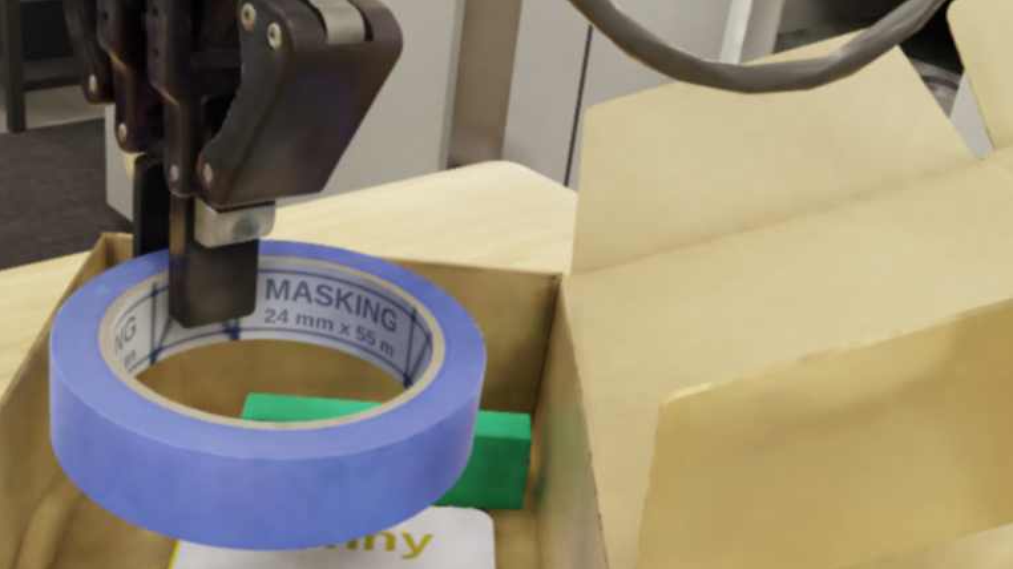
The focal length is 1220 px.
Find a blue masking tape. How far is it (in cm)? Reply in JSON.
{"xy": [375, 317], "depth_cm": 33.0}
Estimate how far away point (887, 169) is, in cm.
39.8
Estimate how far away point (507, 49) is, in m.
1.477
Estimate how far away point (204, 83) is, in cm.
28.1
